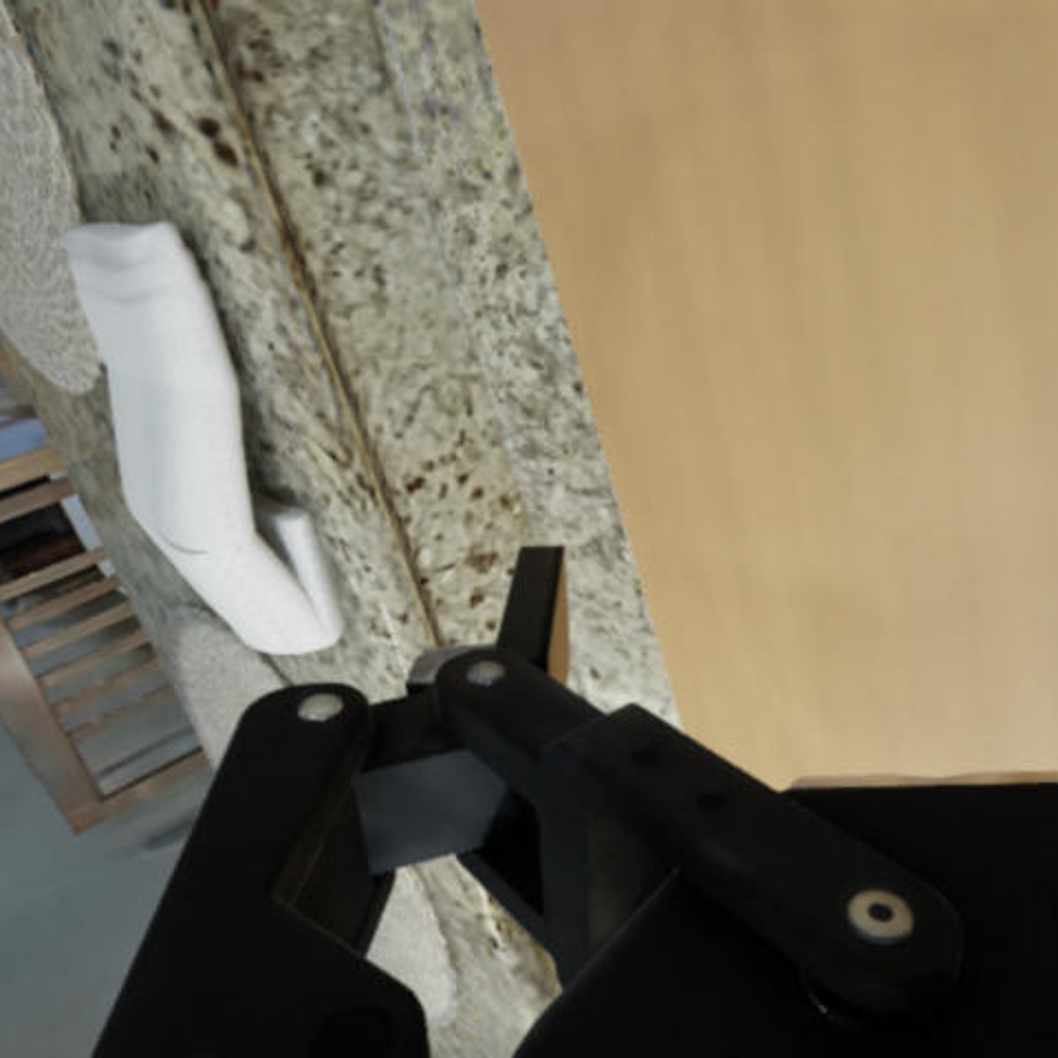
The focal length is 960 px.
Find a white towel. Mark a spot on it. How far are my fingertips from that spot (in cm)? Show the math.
Where the fingertips would meet: at (818, 563), depth ≈ 17.4 cm
White towel: at (170, 481), depth ≈ 45.8 cm
Forward = object depth − fingertip depth = 45.8 − 17.4 = 28.4 cm
Right of the fingertips ≈ -25.9 cm
Down from the fingertips ≈ -2.9 cm
Straight-line distance = √(forward² + right² + down²) = √(28.4² + (-25.9)² + (-2.9)²) = 38.5 cm
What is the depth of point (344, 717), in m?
0.108
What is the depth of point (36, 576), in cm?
130.4
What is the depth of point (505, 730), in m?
0.105
